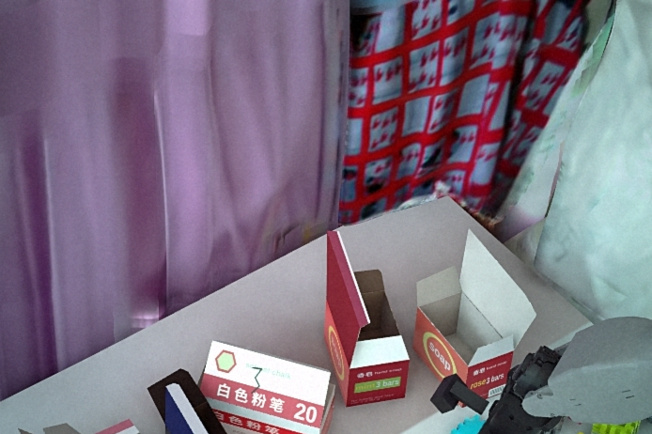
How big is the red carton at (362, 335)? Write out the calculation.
Actual size ≈ 23.9 cm
Edge pixels: (328, 231), (383, 400)
Apparent size = √((383 − 328)² + (400 − 231)²) = 178 px
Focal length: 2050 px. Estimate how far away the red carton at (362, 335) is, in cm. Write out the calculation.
Depth = focal length × actual size / apparent size = 2050 × 23.9 / 178 = 275.3 cm
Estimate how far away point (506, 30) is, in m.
2.83
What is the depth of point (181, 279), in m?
2.88
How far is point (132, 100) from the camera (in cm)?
255.8
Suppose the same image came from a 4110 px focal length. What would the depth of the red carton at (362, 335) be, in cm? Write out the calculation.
Depth = focal length × actual size / apparent size = 4110 × 23.9 / 178 = 551.8 cm
